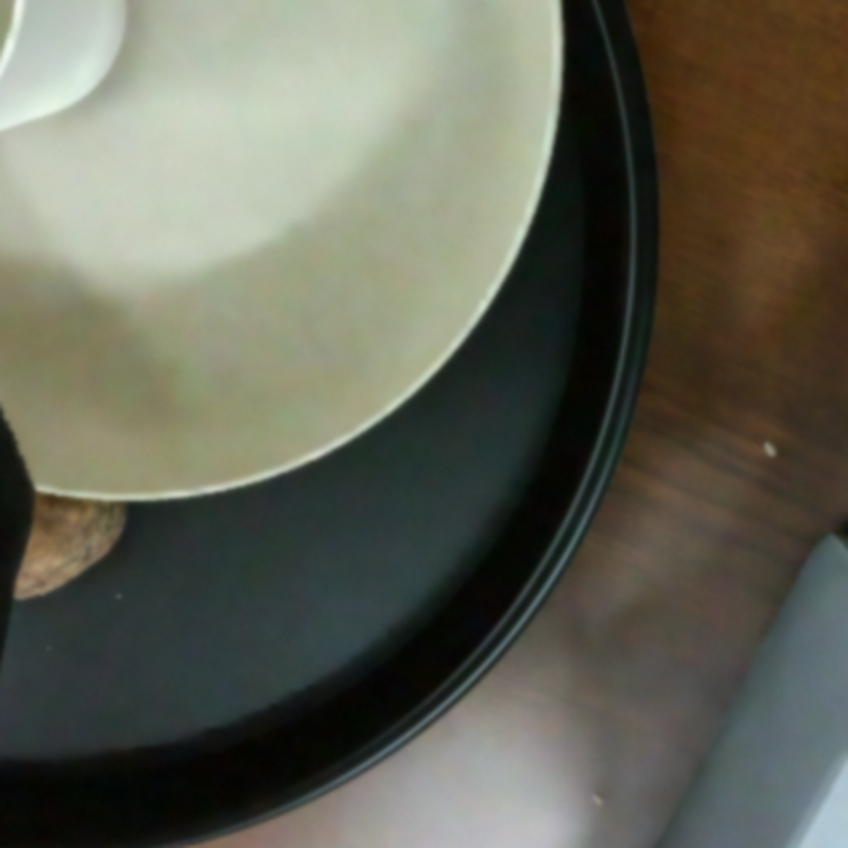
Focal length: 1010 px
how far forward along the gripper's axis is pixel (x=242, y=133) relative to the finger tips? About 16.5cm, forward only.
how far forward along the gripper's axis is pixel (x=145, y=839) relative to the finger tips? About 5.8cm, forward only.
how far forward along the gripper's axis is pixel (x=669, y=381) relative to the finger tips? About 14.1cm, forward only.
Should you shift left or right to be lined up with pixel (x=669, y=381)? Right, I think.
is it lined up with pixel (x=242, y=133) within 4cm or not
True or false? False.
